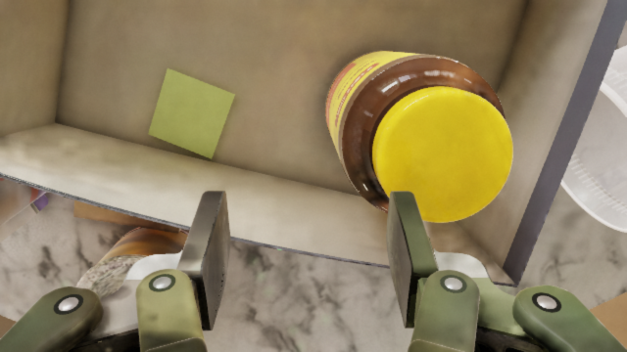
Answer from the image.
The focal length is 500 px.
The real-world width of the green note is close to 5 centimetres.
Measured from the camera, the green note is 35 centimetres away.
